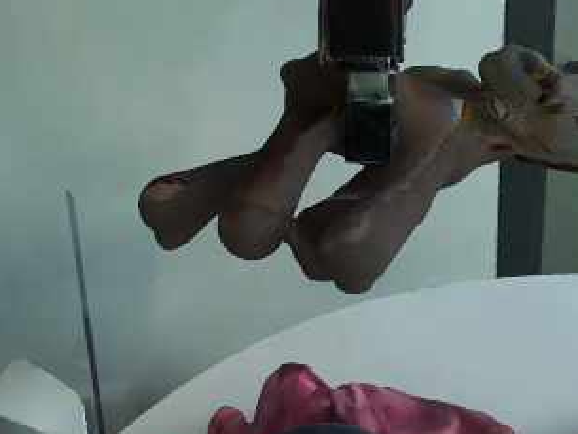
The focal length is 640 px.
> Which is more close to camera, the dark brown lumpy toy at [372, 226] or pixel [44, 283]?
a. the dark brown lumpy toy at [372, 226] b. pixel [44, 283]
a
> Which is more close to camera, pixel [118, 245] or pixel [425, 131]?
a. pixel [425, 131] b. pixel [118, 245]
a
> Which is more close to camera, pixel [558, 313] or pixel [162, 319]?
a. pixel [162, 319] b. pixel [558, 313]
b
